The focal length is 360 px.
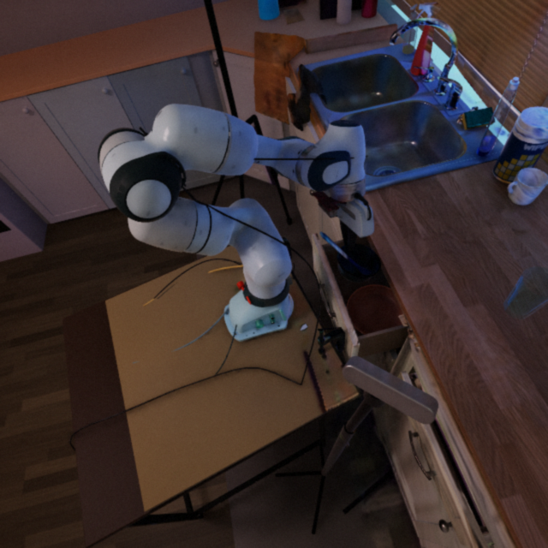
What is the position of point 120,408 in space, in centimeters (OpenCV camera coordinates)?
(-44.7, 39.0, 104.9)

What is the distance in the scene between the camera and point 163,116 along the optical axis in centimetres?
58.7

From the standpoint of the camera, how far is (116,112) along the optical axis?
2120mm

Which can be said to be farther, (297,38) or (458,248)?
(297,38)

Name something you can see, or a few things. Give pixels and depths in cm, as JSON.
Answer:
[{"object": "dish soap bottle", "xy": [490, 138], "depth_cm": 116.1}, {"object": "orange-brown towel", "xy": [268, 90], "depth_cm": 183.7}, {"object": "clear drinking glass", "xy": [536, 290], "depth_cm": 88.9}, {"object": "red spray bottle", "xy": [422, 46], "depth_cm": 143.7}, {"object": "dish cloth", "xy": [306, 86], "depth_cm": 153.1}, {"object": "dark bowl", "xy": [360, 254], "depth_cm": 102.2}]

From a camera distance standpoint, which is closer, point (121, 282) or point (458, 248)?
point (458, 248)

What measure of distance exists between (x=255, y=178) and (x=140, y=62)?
108.3 cm

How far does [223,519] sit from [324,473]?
1.909ft

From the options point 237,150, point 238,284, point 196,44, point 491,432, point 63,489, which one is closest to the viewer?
point 237,150

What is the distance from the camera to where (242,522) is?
158.2 centimetres

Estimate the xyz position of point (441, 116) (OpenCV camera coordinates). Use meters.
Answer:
(0.637, -0.602, 1.372)

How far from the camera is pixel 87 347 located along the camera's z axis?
1.168 meters

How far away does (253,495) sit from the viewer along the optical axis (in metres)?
1.633

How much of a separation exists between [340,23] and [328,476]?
2.226 meters

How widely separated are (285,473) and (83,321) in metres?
1.087

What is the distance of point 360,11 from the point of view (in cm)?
191.5

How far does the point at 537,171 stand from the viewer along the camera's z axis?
42.15 inches

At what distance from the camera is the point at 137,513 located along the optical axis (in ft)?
2.951
